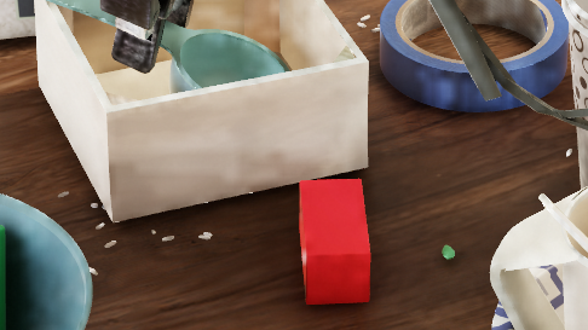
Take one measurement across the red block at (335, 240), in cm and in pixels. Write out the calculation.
Physical size ≈ 3.1 cm
Endpoints: (301, 242), (368, 240)
Apparent size = sqrt((368 - 301)^2 + (242 - 240)^2) = 67 px
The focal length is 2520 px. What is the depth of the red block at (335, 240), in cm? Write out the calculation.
Distance from the camera = focal length * physical size / apparent size = 2520 * 3.1 / 67 = 116.6 cm
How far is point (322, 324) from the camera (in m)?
1.134
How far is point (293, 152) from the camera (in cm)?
121.6
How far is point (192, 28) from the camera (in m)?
1.313
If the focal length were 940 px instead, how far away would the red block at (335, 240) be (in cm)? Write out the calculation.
Distance from the camera = focal length * physical size / apparent size = 940 * 3.1 / 67 = 43.5 cm
